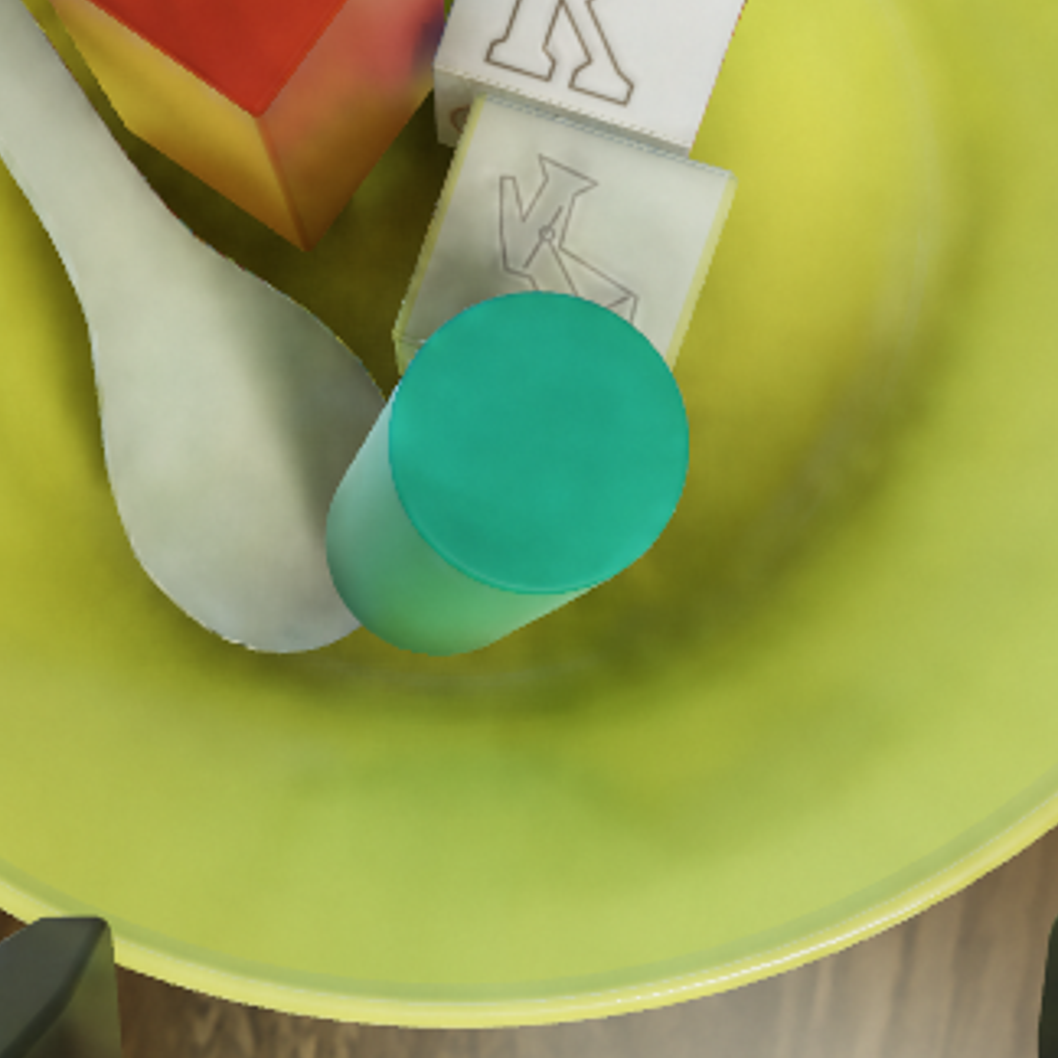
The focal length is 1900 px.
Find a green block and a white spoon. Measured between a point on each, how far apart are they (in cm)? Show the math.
Green block: at (478, 488), depth ≈ 17.4 cm
White spoon: at (210, 357), depth ≈ 22.5 cm
Difference across the image ≈ 3.3 cm
Depth difference = 22.5 - 17.4 = 5.1 cm
Straight-line distance = √(difference across the image² + depth difference²) = √(3.3² + 5.1²) = 6.1 cm
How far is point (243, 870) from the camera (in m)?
0.193
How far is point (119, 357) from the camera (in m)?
0.214
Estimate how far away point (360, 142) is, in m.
0.222
